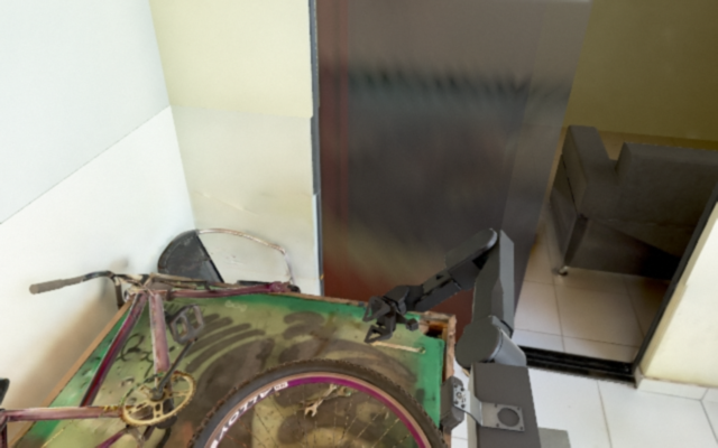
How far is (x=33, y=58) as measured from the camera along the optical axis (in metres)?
1.495

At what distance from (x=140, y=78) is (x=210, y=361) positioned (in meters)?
1.144

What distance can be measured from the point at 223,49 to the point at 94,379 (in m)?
1.301

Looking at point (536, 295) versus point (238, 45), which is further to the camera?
point (536, 295)

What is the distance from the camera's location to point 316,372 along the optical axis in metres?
1.349

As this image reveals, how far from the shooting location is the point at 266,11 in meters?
1.919

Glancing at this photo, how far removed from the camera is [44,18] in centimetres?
151.6

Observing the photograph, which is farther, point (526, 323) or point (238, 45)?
point (526, 323)

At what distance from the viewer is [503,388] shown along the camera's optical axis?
101.1 cm

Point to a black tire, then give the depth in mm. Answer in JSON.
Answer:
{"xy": [235, 400], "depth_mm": 1269}

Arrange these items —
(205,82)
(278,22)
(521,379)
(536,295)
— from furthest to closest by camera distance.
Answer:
(536,295) > (205,82) > (278,22) > (521,379)

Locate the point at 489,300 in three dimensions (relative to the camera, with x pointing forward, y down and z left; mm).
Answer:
(1228, 184, -313)

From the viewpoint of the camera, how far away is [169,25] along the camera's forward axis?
202.8 cm

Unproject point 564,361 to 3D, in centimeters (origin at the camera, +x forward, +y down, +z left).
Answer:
(263.5, 70.6, -105.8)

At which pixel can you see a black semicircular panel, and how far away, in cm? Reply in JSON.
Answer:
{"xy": [177, 258], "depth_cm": 229.4}

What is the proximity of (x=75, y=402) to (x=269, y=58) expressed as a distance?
1367mm

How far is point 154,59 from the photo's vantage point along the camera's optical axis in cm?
207.6

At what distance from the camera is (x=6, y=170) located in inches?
57.24

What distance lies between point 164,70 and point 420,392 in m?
1.638
